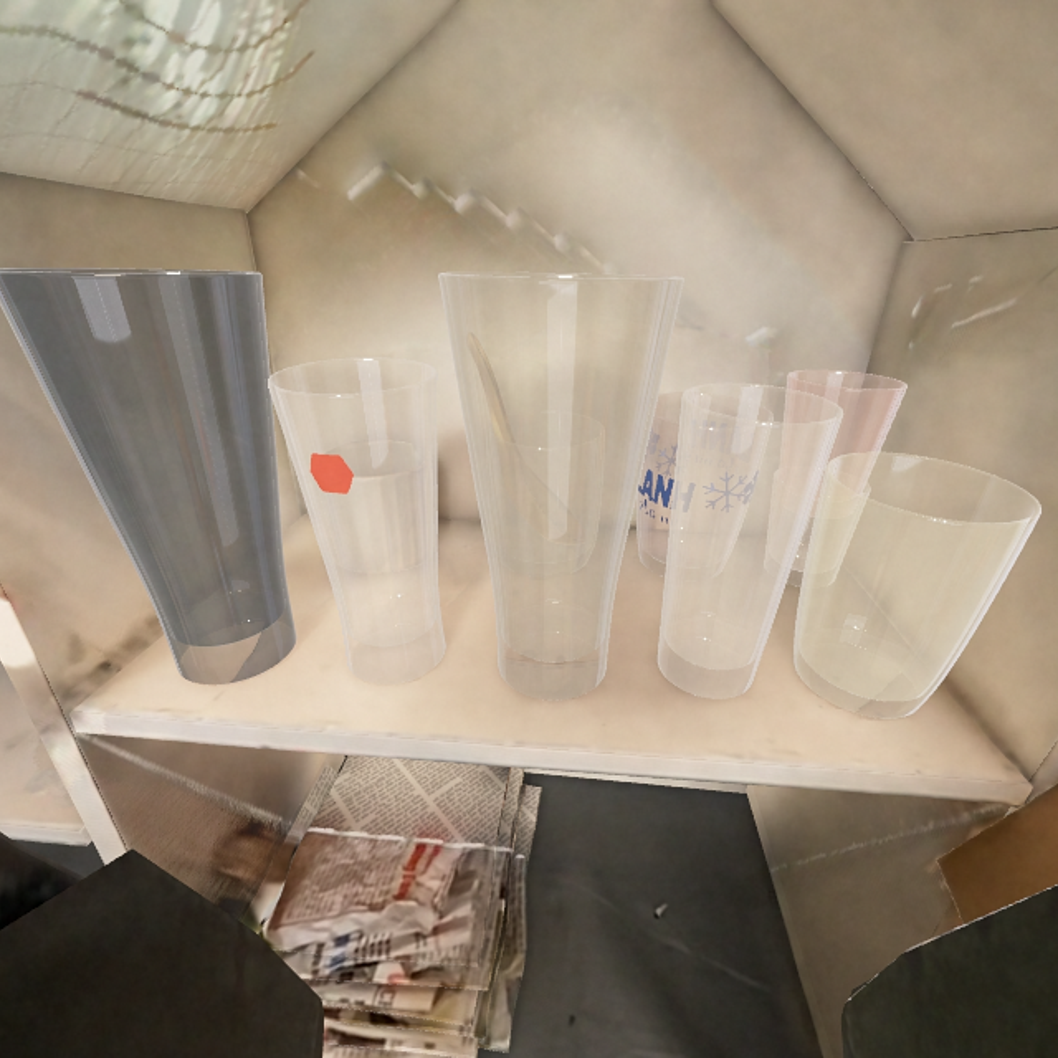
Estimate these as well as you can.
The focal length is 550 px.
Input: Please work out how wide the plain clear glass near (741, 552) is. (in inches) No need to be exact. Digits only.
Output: 2
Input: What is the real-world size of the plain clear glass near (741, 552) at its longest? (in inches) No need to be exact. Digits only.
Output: 5
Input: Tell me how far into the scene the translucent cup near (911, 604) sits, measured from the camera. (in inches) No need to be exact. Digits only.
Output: 8
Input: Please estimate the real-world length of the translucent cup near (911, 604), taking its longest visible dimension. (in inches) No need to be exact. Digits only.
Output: 5
